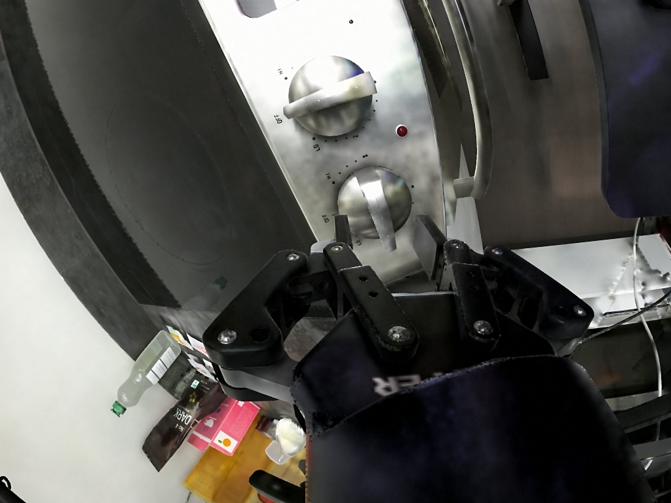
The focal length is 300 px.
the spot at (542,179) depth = 91.5 cm
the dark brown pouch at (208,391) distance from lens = 60.8 cm
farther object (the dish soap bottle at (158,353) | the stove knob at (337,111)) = The dish soap bottle
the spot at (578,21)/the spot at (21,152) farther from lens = The spot at (578,21)
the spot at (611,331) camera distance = 61.4 cm
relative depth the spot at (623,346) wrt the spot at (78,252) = 8.0 cm
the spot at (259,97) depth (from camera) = 17.4 cm
